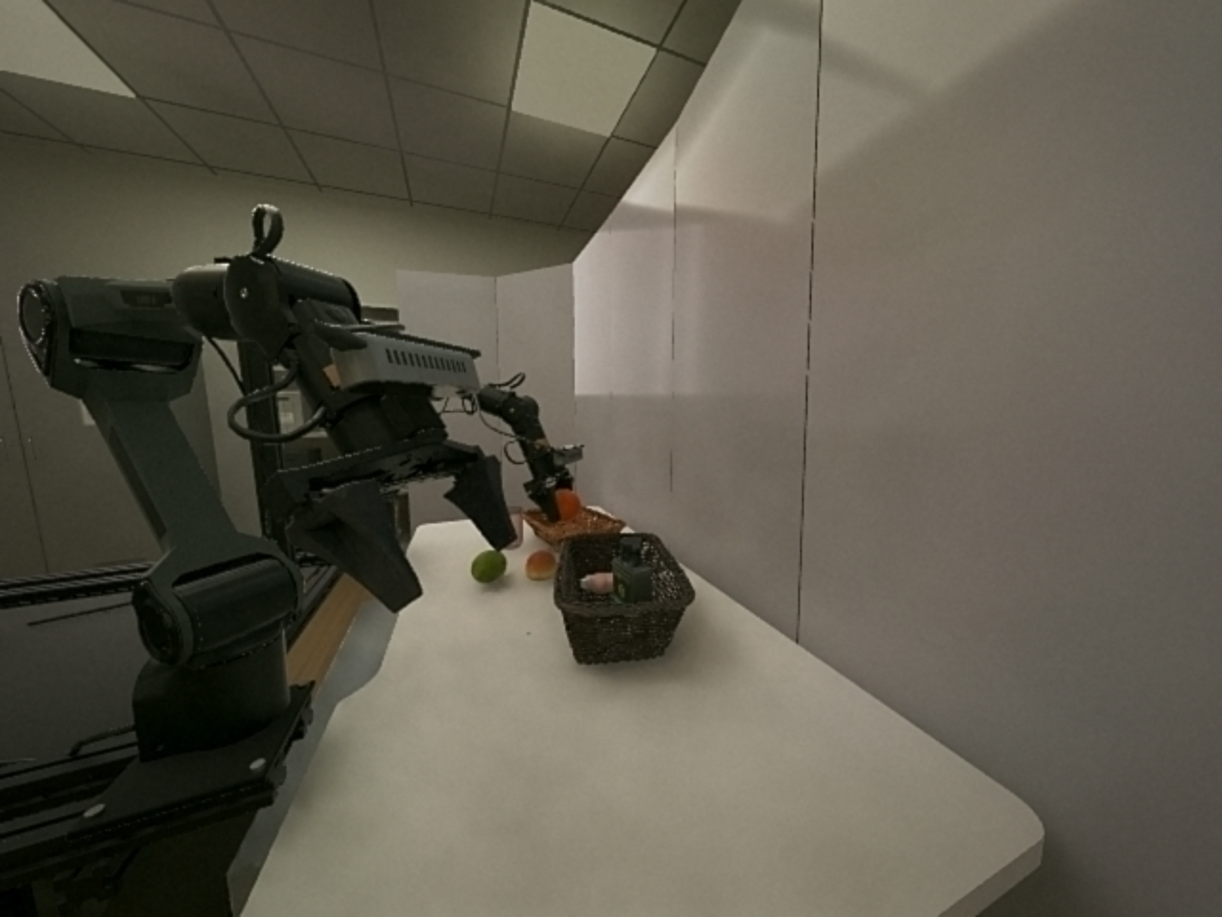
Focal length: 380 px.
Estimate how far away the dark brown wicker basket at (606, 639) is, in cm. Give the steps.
Physical size ≈ 19.3 cm
Opposite edges: (553, 602), (692, 588)
Size in the image = sqrt((692 - 553)^2 + (602 - 588)^2) = 140 px
Distance = focal length * physical size / size in the image = 380 * 19.3 / 140 = 52.4 cm
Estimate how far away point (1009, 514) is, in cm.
33.2
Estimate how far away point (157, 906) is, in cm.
51.5
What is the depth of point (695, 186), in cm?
76.5
